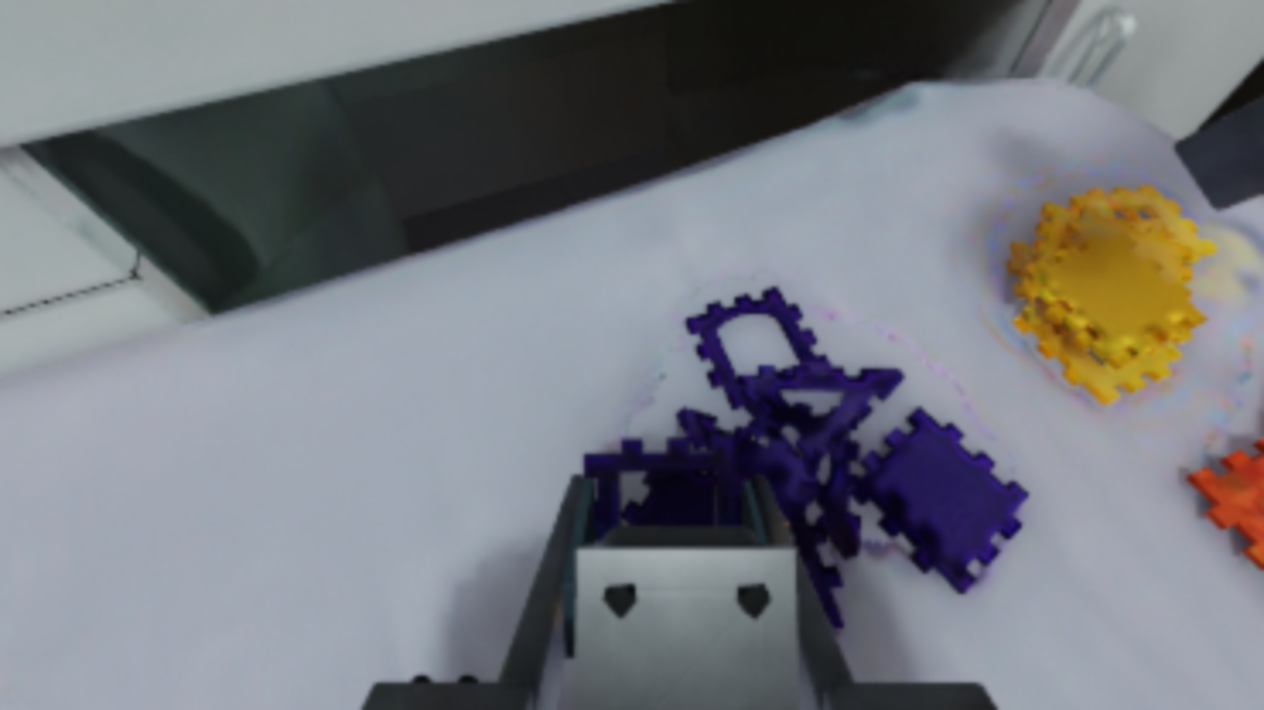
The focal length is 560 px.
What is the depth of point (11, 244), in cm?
19.9
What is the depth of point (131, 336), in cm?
24.6
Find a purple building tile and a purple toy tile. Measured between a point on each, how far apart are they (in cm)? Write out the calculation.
Purple building tile: pixel (811, 442), depth: about 20.9 cm
Purple toy tile: pixel (848, 547), depth: about 19.2 cm
Offset across the image: about 3.3 cm
Depth offset = 20.9 - 19.2 = 1.7 cm
Straight-line distance = sqrt(offset across the image^2 + depth offset^2) = sqrt(3.3^2 + 1.7^2) = 3.7 cm
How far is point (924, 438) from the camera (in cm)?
21.1
